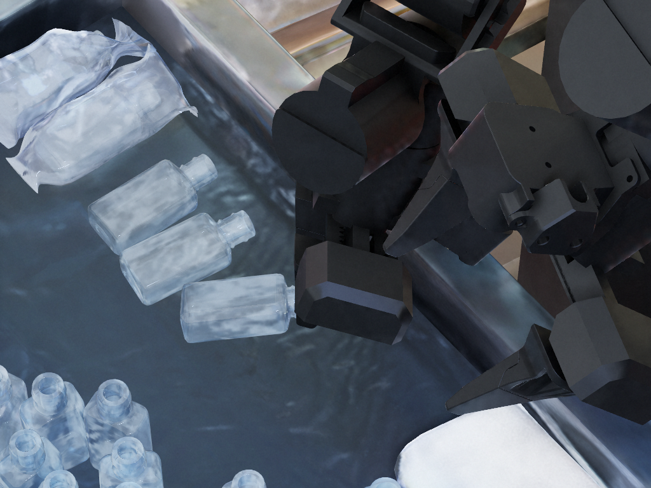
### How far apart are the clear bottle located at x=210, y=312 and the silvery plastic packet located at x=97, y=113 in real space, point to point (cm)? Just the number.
18

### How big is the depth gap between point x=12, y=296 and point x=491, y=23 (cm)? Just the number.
23

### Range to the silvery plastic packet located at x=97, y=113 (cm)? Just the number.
164

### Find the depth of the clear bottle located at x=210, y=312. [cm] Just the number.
153

